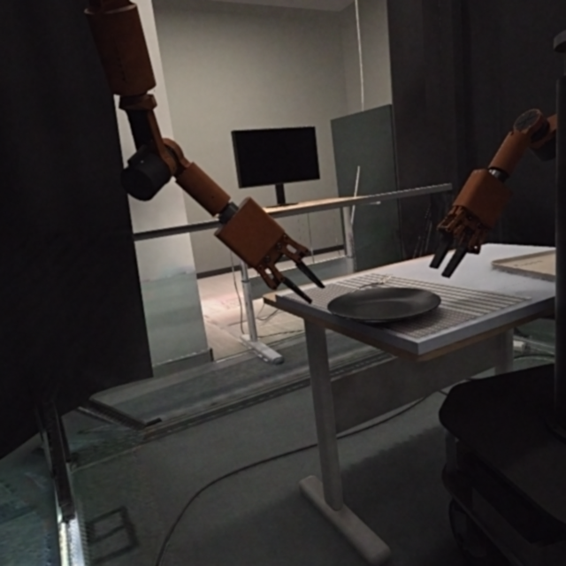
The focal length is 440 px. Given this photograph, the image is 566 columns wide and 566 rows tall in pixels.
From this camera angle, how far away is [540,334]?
2.225 meters

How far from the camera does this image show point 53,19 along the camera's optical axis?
130.6cm

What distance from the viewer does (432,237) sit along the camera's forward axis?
2.308 m

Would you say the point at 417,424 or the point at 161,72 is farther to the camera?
the point at 161,72

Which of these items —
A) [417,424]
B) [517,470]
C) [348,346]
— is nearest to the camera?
[517,470]

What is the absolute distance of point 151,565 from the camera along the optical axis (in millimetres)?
1091

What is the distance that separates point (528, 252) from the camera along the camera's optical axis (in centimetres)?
124.0

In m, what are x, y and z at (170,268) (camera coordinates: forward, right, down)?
(2.238, -0.573, -0.074)

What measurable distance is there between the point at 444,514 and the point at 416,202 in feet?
6.415

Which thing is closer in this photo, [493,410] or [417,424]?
[493,410]

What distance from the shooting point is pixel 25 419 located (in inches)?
57.77

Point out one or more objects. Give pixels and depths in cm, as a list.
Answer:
- beige rectangular tray (537, 265): 105.6 cm
- black round plate (363, 310): 83.6 cm

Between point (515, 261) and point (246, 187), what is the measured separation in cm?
167.7

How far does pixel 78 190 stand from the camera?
54.80 inches

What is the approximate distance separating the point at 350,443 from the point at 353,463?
4.44 inches

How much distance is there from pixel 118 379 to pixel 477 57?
2.182m

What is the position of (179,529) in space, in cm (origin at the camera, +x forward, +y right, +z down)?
(120.1, -28.3, 67.2)

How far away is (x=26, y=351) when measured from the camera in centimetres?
140.8
